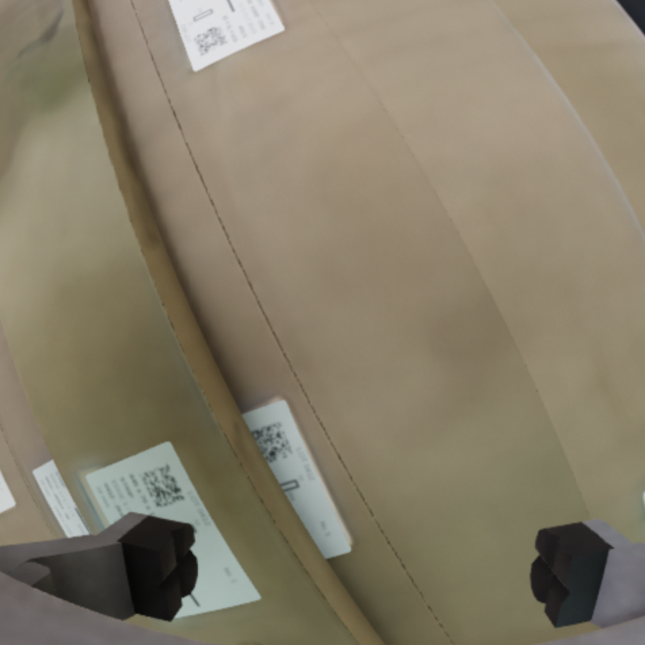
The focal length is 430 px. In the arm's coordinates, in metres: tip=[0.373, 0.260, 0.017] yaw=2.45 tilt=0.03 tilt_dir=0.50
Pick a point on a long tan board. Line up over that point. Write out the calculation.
Long tan board: at (371, 569)
Spot straight below the gripper: (367, 476)
Gap right in the image ≈ 0.002 m
Gap up in the image ≈ -0.039 m
Image right, in the arm's axes = (cos(yaw), sin(yaw)) = (cos(2.45), sin(2.45)) = (-0.770, 0.638)
Image up, in the arm's axes = (-sin(yaw), cos(yaw)) = (-0.638, -0.770)
Move = gap right · image right + gap up · image up = 0.002 · (-0.770, 0.638) + (-0.039) · (-0.638, -0.770) = (0.023, 0.031) m
Goal = tip + move = (0.373, 0.260) + (0.023, 0.031) = (0.396, 0.291) m
Length of the move = √(0.023² + 0.031²) = 0.039 m
Lined up before moving (within 0.02 m)? 0.039 ≥ 0.02, so no
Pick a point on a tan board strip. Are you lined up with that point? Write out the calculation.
Tan board strip: at (610, 79)
Spot straight below the gripper: (367, 476)
Gap right in the image ≈ 0.102 m
Gap up in the image ≈ 0.153 m
Image right, in the arm's axes = (cos(yaw), sin(yaw)) = (cos(2.45), sin(2.45)) = (-0.770, 0.638)
Image up, in the arm's axes = (-sin(yaw), cos(yaw)) = (-0.638, -0.770)
Move = gap right · image right + gap up · image up = 0.102 · (-0.770, 0.638) + 0.153 · (-0.638, -0.770) = (-0.176, -0.053) m
Goal = tip + move = (0.373, 0.260) + (-0.176, -0.053) = (0.197, 0.207) m
Length of the move = √((-0.176)² + (-0.053)²) = 0.184 m
Lined up (within 0.02 m)? 0.184 ≥ 0.02, so no
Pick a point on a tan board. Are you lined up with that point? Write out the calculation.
Tan board: at (485, 156)
Spot straight below the gripper: (367, 476)
Gap right in the image ≈ 0.041 m
Gap up in the image ≈ 0.110 m
Image right, in the arm's axes = (cos(yaw), sin(yaw)) = (cos(2.45), sin(2.45)) = (-0.770, 0.638)
Image up, in the arm's axes = (-sin(yaw), cos(yaw)) = (-0.638, -0.770)
Move = gap right · image right + gap up · image up = 0.041 · (-0.770, 0.638) + 0.110 · (-0.638, -0.770) = (-0.102, -0.059) m
Goal = tip + move = (0.373, 0.260) + (-0.102, -0.059) = (0.271, 0.201) m
Length of the move = √((-0.102)² + (-0.059)²) = 0.118 m
Lined up (within 0.02 m)? 0.118 ≥ 0.02, so no
